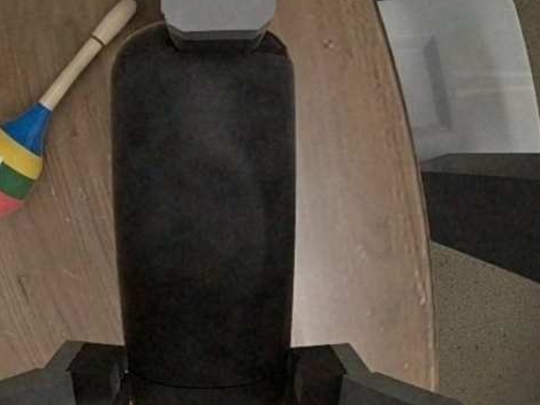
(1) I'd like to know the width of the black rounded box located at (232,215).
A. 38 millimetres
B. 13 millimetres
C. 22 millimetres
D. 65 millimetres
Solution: A
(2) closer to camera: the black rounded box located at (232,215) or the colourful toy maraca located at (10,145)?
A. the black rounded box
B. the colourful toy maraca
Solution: A
